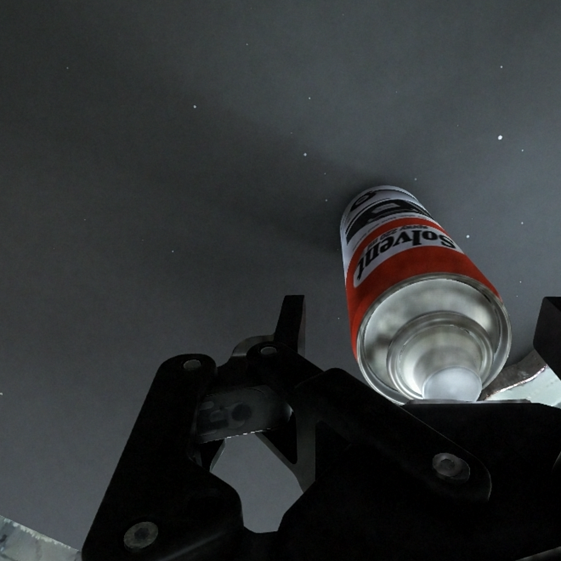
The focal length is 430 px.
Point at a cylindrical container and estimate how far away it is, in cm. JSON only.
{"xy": [412, 328], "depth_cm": 12.6}
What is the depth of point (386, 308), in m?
0.136
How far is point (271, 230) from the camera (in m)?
0.269
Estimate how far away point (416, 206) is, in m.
0.214
